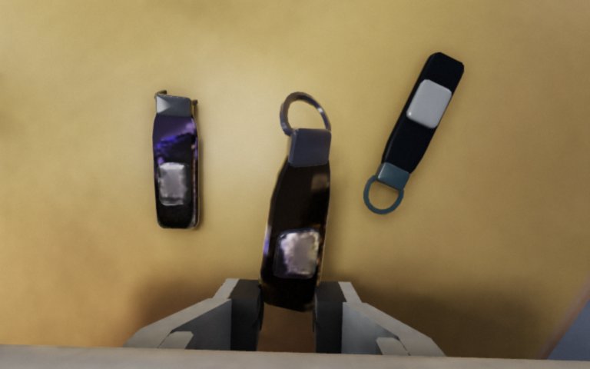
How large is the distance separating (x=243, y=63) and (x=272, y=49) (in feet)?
0.056

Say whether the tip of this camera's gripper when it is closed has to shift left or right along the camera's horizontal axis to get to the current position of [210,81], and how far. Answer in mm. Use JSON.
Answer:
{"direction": "left", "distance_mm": 43}

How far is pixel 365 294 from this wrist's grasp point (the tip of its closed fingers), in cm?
5.3

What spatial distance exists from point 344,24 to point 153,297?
0.182m

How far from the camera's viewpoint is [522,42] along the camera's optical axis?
0.113 meters

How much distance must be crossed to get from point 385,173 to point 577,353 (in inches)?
20.91

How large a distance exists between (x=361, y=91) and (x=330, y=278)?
103mm

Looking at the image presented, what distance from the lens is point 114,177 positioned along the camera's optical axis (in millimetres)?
115

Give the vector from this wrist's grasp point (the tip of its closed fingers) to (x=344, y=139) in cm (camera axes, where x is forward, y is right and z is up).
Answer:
(2.8, 3.0, 7.0)

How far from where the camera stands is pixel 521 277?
115 millimetres

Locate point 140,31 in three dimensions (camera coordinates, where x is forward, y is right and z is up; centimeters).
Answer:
(11.4, -8.4, 8.3)

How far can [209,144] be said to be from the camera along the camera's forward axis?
0.377ft

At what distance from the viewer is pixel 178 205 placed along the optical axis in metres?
0.110

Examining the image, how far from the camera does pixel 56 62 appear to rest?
11.5 cm

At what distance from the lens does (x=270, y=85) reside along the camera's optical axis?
11.4 centimetres

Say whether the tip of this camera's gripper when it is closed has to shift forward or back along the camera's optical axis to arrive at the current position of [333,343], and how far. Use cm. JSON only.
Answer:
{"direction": "back", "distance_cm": 1.9}

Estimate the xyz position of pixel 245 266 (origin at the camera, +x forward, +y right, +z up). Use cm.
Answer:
(11.6, -2.7, -4.5)

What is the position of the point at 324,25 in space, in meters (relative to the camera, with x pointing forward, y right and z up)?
(0.114, 0.016, 0.086)

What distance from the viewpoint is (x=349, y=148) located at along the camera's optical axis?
0.376 ft

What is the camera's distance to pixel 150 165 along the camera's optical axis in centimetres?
11.5

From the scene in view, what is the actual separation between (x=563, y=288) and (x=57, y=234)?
28.0cm

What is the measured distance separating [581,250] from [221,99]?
0.700 feet
